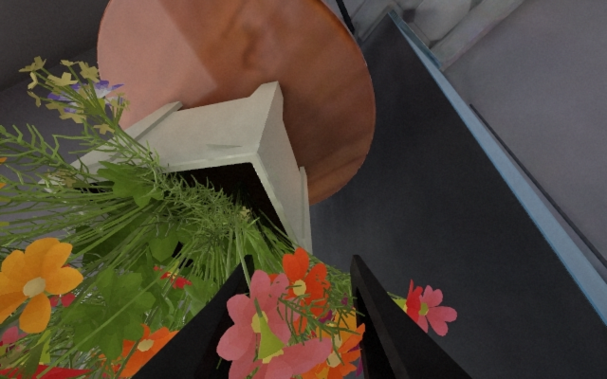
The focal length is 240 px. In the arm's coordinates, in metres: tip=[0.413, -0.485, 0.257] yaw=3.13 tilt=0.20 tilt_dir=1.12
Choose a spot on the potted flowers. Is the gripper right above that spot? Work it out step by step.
Potted flowers: at (212, 173)
Where the gripper would land: (317, 103)
Error right in the picture ~ -0.082 m
Error up in the picture ~ -0.019 m
Picture right, in the arm's axes = (cos(yaw), sin(yaw)) = (cos(3.13), sin(3.13)) = (-1.000, 0.012)
Picture up, in the arm's axes = (-sin(yaw), cos(yaw)) = (-0.012, -1.000)
Move = error right * picture right + error up * picture up = -0.082 * (-1.000, 0.012) + (-0.019) * (-0.012, -1.000) = (0.082, 0.018) m
Goal = tip + move = (0.413, -0.485) + (0.082, 0.018) = (0.495, -0.467) m
Length of the move = sqrt(0.082**2 + 0.018**2) = 0.084 m
Lined up (within 0.02 m)? 0.084 >= 0.02, so no
